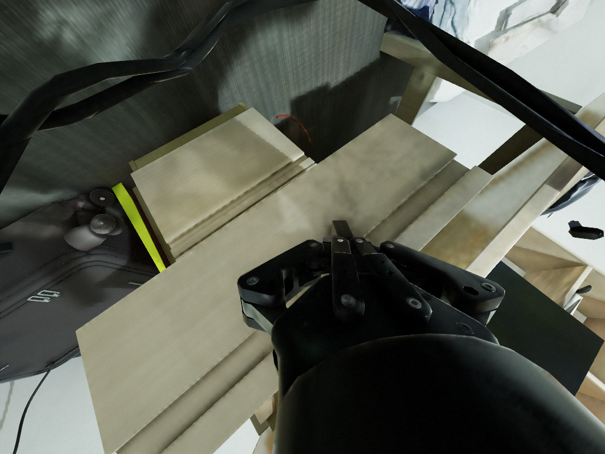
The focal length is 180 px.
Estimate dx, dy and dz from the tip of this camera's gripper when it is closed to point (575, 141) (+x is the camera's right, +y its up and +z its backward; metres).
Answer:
(0.030, 0.023, 0.128)

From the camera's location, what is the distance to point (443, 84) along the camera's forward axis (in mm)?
907

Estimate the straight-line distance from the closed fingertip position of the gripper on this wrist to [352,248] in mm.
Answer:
51

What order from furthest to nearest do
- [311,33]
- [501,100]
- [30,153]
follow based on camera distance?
[311,33] > [30,153] > [501,100]

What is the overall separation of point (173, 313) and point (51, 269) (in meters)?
0.515

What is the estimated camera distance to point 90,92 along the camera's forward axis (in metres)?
0.401

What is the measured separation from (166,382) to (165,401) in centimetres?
1.1

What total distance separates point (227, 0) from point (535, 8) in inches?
54.10

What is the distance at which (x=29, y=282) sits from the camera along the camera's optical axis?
15.61 inches

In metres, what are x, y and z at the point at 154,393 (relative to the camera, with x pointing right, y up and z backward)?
(-0.106, -0.120, -0.132)

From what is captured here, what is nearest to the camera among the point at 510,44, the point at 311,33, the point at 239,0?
the point at 239,0

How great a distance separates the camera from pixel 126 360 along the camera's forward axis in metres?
0.141

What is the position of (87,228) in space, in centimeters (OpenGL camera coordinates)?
(-50.4, -0.3, -43.1)

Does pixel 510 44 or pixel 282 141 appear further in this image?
pixel 510 44

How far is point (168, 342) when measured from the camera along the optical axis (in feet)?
0.475

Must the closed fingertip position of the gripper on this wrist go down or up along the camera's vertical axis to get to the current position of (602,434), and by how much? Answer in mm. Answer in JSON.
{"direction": "down", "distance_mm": 28}

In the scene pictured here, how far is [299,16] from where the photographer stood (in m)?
0.555

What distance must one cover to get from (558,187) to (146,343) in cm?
59.6

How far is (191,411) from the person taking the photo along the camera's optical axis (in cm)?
13.3

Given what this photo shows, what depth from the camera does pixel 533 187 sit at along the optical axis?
334 millimetres

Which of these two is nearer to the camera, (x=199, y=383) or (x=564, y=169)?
(x=199, y=383)

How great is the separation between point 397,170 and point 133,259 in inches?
27.41

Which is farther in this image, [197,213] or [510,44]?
[510,44]

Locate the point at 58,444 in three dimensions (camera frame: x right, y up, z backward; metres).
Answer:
(-0.843, -0.751, -0.634)

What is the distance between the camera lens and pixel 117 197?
21.07 inches

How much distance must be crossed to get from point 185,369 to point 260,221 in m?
0.130

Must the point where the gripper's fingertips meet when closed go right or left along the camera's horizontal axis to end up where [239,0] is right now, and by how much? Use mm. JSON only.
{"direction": "left", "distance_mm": 57}
